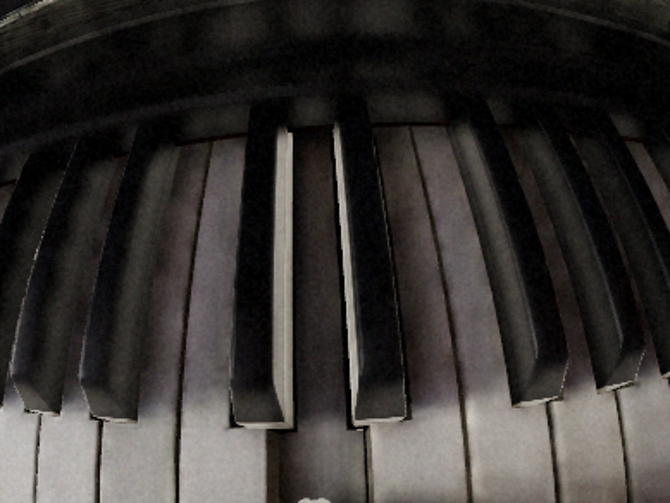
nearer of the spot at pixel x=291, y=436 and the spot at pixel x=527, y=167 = the spot at pixel x=291, y=436
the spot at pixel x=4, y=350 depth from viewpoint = 0.095 m
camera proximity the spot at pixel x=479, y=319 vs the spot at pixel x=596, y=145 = the spot at pixel x=479, y=319
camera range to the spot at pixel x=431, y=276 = 0.106 m
